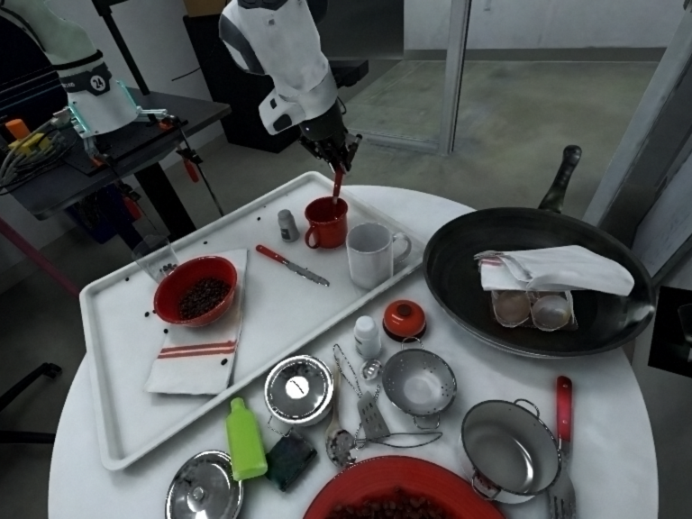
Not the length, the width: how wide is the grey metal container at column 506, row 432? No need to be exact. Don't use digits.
eleven centimetres
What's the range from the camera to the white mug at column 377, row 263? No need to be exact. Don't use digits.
fifty-eight centimetres
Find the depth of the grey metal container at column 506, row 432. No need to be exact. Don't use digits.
forty-three centimetres
